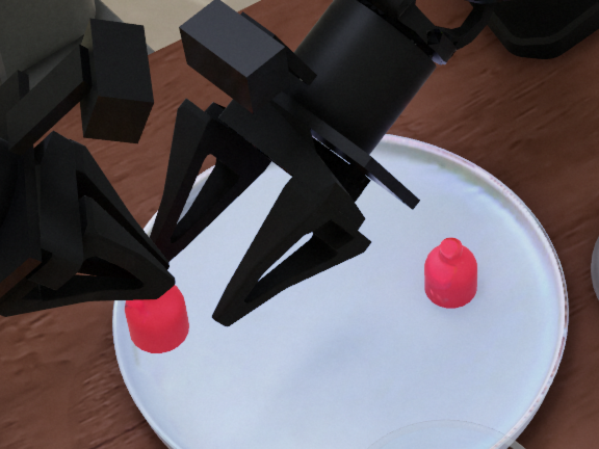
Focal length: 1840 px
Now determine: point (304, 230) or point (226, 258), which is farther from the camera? Point (226, 258) is farther.
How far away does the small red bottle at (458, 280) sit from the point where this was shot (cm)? Estimated at 95.5 centimetres.
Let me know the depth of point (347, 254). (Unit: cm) Estimated at 86.0 centimetres.
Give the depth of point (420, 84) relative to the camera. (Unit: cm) 84.9 centimetres.
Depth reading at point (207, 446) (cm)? Point (207, 446) sits about 93.0 centimetres away.
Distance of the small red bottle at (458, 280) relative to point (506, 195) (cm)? Somewhere around 7.6 centimetres.
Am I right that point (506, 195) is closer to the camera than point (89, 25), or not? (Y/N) N
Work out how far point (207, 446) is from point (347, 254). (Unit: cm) I'd say 13.9 centimetres.
